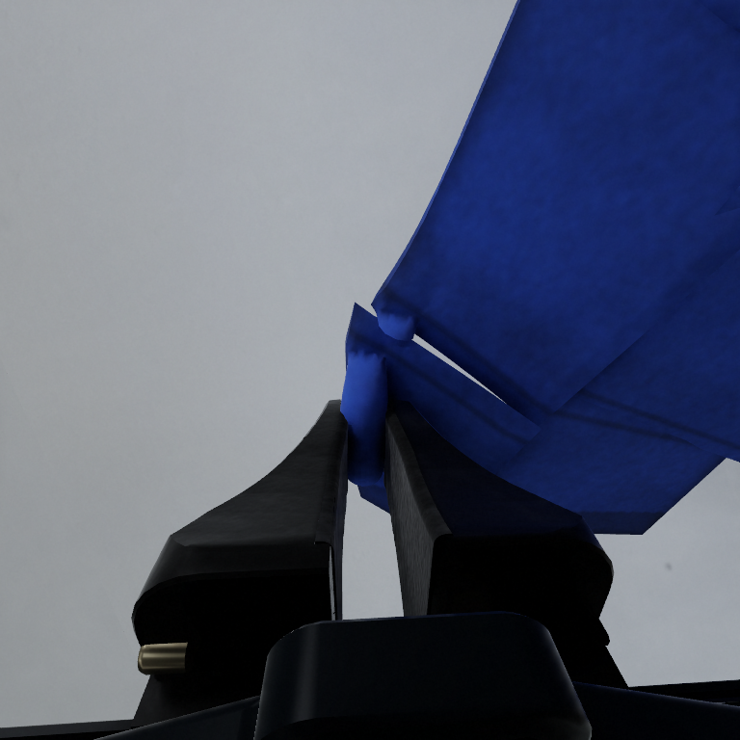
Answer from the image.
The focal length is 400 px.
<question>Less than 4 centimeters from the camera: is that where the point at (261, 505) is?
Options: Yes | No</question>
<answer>No</answer>
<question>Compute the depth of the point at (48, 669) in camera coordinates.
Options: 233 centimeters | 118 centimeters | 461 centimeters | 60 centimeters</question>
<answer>60 centimeters</answer>
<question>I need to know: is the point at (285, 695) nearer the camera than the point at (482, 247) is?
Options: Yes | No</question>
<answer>Yes</answer>
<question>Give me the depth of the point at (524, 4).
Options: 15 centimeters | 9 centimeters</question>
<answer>9 centimeters</answer>
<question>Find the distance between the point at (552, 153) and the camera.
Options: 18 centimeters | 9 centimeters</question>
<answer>9 centimeters</answer>
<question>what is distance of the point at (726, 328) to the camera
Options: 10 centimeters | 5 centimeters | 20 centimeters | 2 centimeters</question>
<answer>10 centimeters</answer>
